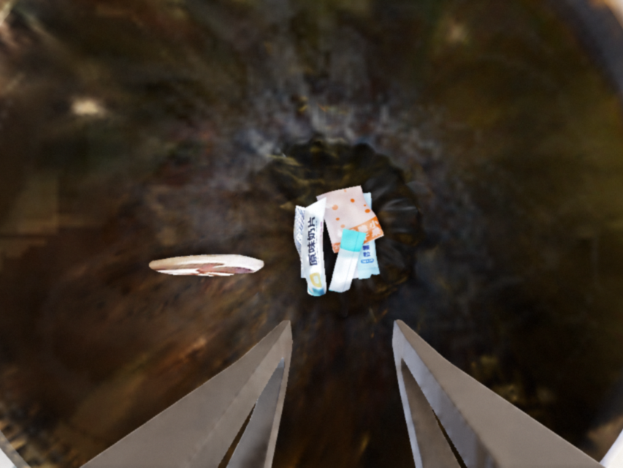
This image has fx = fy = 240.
Query: Between the spot at (x=618, y=315) and the snack packet seen at (x=353, y=210), how far is it? (in inches) A rough figure will do. Write numbers in words.
Result: eight inches
Query: Between the spot at (x=298, y=341) and the spot at (x=592, y=278), how far is it? (in inches) A rough figure will do. Write numbers in words.
Result: nine inches
Query: Between the spot at (x=25, y=382) and the spot at (x=392, y=169), how far is it? (in inches) A rough figure will do. Write numbers in words.
Result: eleven inches
Query: Camera distance of the snack packet seen at (x=353, y=210)? (in inches) A rough figure will do. Write numbers in words.
Result: ten inches
Query: Distance from camera to the spot at (x=368, y=187) minus distance to the spot at (x=592, y=278): what is it? (in inches) A rough figure will do. Write numbers in words.
Result: six inches
